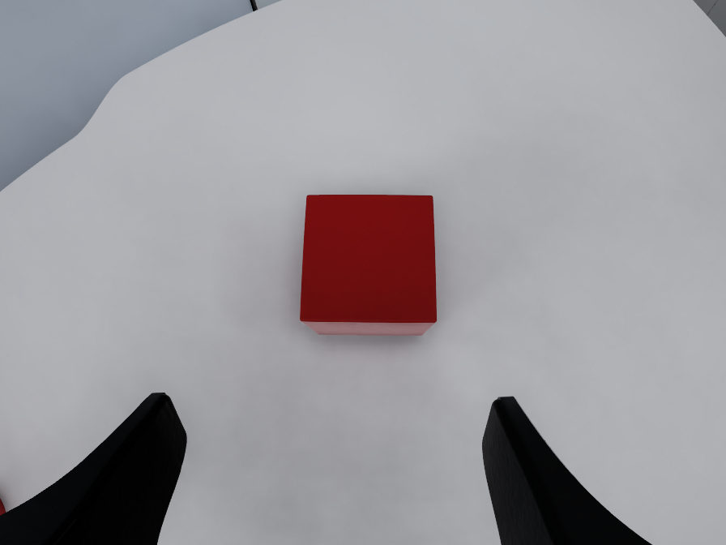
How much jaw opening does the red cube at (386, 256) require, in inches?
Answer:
Roughly 1.8 inches.
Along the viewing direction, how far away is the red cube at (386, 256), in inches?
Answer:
Roughly 5.9 inches.
